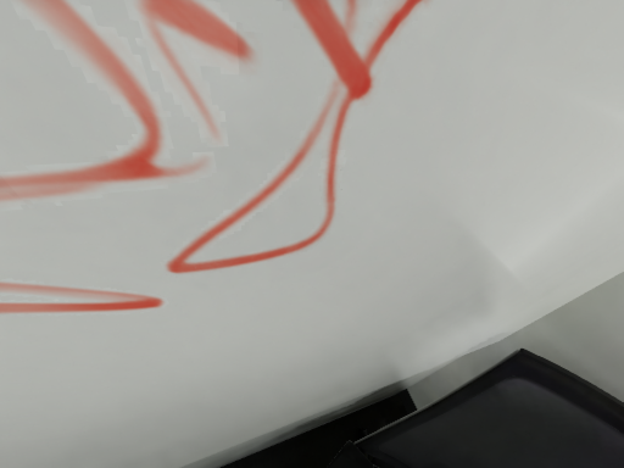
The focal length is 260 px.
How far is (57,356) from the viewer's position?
0.280 feet

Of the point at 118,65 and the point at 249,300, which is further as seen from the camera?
the point at 249,300

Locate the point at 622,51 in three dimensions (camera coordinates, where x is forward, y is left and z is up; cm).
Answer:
(6.8, -8.2, 4.8)

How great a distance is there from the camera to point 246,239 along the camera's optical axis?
7.3cm

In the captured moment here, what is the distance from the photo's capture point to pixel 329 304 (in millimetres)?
127

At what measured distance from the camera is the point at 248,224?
69 mm

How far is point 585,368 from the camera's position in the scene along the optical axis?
57.4cm

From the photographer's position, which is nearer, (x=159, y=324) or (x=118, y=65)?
(x=118, y=65)

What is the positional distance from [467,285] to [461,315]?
0.292 feet

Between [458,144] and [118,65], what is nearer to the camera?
[118,65]

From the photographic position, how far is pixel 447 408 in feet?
1.731

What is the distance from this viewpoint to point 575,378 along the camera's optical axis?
1.414ft

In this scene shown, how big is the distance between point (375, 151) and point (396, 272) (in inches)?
3.00

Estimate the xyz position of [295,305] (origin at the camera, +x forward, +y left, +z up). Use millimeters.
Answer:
(115, 7, -32)

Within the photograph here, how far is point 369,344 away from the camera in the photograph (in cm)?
21.7

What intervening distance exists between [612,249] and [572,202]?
8.27 inches

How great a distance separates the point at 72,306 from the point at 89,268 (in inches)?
0.70
